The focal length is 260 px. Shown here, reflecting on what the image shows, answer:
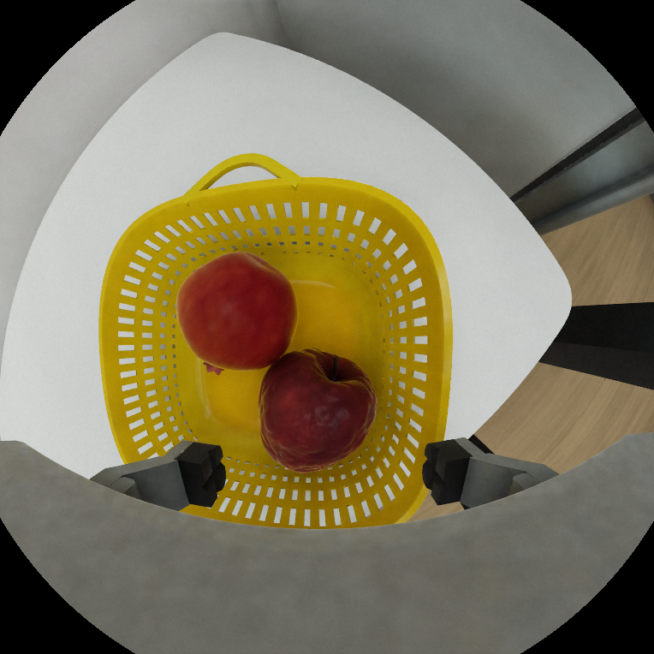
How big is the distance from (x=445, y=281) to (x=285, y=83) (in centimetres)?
26.1

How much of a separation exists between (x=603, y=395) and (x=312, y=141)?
1741 mm

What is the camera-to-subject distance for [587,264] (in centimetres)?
81.6

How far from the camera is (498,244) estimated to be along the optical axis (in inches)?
6.80

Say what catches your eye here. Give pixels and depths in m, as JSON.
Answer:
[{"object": "pomegranate", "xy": [218, 309], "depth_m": 0.115}, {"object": "dark red fruit", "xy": [334, 412], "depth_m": 0.117}, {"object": "yellow plastic basket", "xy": [350, 326], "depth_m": 0.183}]

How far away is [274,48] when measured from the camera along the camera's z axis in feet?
0.60

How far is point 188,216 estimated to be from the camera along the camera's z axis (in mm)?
124

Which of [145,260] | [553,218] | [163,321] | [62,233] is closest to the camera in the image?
[145,260]

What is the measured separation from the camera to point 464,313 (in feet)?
0.58

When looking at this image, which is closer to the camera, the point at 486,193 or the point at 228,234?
the point at 228,234

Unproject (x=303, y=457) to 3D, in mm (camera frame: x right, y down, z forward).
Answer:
(-12, 69, 126)

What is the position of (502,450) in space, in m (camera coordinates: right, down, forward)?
(0.777, 0.547, 0.883)

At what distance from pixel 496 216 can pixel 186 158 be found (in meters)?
0.29

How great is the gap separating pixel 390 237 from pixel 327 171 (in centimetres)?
7.4

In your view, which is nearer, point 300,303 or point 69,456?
point 300,303

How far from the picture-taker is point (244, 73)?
0.19 meters

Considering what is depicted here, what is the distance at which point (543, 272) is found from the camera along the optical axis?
169mm

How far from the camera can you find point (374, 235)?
12.8 cm
